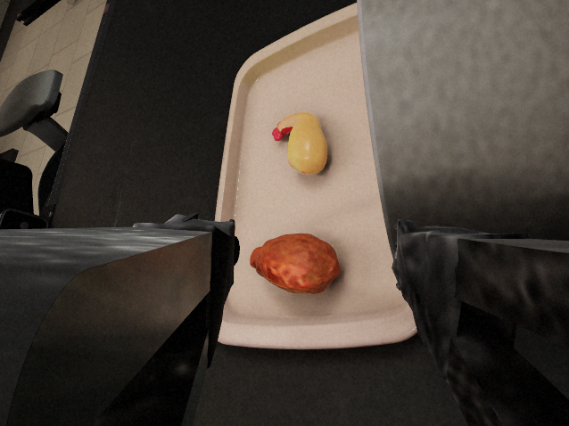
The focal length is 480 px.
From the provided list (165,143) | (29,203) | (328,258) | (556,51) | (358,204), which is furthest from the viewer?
(29,203)

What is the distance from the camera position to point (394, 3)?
14.3 centimetres

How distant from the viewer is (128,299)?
34mm

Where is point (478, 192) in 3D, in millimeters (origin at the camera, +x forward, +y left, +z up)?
(143, -56, 6)

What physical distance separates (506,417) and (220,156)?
330mm

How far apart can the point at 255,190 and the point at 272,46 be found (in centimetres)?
11.4

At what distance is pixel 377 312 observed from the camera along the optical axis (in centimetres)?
25.0

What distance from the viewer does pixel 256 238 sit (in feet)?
1.05

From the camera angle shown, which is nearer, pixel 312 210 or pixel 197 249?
pixel 197 249

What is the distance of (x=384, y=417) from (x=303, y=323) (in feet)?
0.20

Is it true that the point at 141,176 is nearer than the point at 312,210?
No

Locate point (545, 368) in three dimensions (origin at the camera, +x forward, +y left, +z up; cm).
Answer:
(20.4, -10.7, -6.4)

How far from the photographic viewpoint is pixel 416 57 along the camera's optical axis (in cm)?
13.7

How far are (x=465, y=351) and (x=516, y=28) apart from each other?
9.8cm

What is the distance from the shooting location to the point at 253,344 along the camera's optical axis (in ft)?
0.92

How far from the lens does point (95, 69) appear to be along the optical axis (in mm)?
576

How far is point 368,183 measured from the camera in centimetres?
28.2

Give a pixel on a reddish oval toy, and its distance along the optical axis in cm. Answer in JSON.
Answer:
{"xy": [295, 256], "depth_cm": 25.6}
